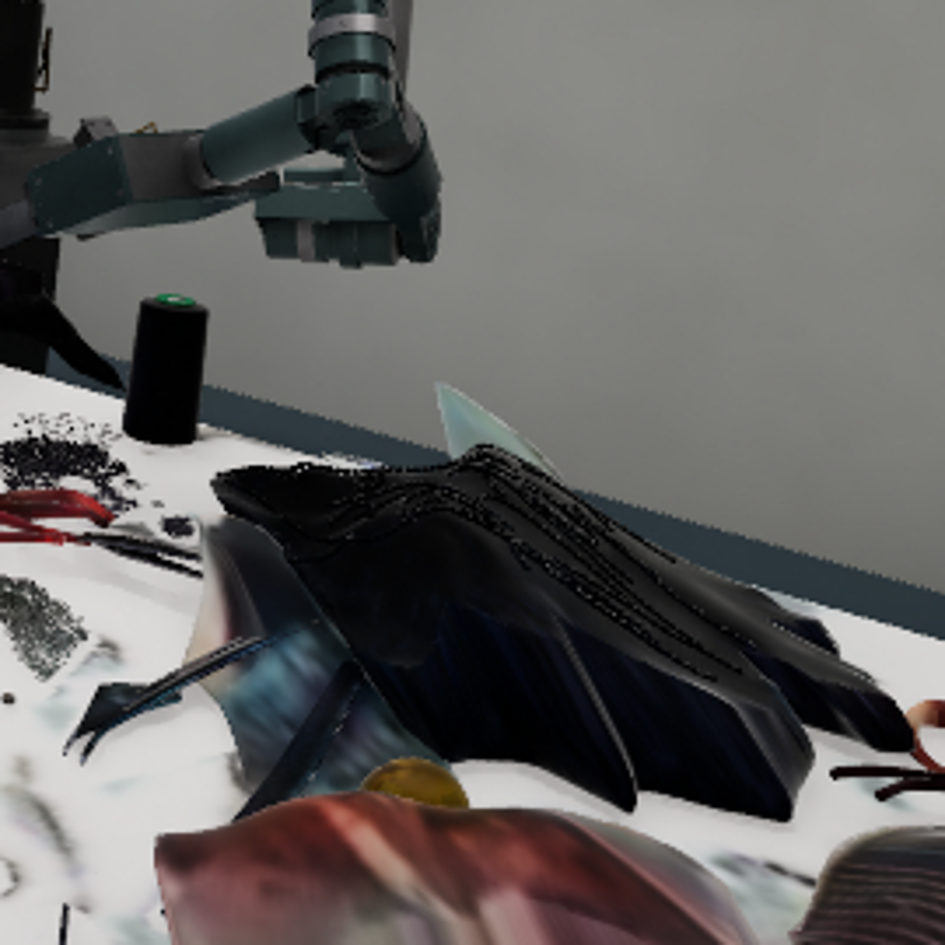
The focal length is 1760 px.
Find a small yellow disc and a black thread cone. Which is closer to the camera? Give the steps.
Small yellow disc: at (407, 775), depth ≈ 74.8 cm
Black thread cone: at (166, 400), depth ≈ 133.7 cm
Comparison: 74.8 < 133.7
Closer: small yellow disc
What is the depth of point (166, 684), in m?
0.939
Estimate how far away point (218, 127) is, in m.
1.102
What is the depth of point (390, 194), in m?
1.236
